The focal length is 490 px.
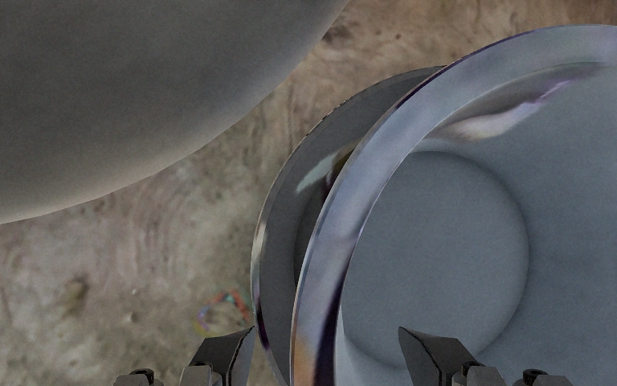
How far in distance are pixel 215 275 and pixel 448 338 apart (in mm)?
190

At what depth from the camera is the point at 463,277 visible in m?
0.330

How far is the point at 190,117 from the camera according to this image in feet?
0.384

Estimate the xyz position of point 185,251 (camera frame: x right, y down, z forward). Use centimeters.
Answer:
(-7.6, 3.6, 30.4)

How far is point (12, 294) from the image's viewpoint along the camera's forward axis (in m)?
0.286

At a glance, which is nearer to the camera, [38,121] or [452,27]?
[38,121]

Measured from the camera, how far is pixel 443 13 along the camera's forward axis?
0.330 metres

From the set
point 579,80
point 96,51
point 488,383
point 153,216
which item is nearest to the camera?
point 96,51

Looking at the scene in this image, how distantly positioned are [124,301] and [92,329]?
0.024 metres

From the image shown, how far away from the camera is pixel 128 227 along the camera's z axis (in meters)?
0.297

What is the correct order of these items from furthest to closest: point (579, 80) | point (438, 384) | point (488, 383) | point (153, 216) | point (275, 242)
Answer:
point (153, 216), point (275, 242), point (579, 80), point (438, 384), point (488, 383)

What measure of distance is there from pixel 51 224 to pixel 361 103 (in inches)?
7.58

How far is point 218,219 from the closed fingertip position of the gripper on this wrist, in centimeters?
14.4

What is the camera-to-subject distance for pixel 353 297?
315 mm

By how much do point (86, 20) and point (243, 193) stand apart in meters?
0.238

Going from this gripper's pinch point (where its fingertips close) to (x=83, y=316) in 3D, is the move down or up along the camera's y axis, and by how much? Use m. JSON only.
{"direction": "down", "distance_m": 0.022}

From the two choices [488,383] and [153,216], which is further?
[153,216]

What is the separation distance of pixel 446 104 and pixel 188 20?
0.114 m

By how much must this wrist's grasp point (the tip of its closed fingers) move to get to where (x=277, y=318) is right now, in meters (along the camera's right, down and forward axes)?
(-0.024, 0.019, 0.096)

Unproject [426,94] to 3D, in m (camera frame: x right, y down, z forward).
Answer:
(0.041, -0.035, 0.173)

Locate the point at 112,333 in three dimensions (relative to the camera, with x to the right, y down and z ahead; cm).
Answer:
(-11.9, 8.5, 29.8)

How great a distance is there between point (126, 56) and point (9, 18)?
0.018 meters

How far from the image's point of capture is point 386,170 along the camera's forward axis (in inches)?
6.74

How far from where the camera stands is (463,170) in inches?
12.83

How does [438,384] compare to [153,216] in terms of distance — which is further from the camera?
[153,216]

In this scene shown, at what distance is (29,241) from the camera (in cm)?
28.7

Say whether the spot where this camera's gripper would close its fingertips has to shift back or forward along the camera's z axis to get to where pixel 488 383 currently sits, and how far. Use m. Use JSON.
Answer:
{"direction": "back", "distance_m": 0.085}
